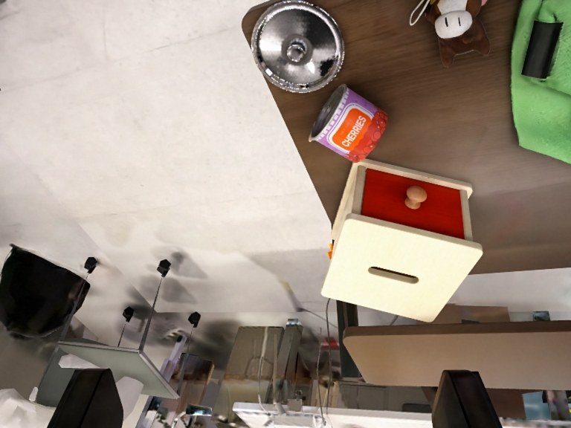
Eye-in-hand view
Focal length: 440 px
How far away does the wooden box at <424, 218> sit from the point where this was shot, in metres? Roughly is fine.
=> 0.49 metres
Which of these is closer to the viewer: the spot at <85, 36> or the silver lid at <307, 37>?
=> The silver lid at <307, 37>
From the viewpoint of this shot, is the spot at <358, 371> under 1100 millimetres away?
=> Yes
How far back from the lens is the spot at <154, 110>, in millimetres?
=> 1464 millimetres
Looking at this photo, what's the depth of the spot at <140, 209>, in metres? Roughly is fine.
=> 1.85 metres
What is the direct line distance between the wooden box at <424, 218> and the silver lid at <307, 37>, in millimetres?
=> 230 millimetres
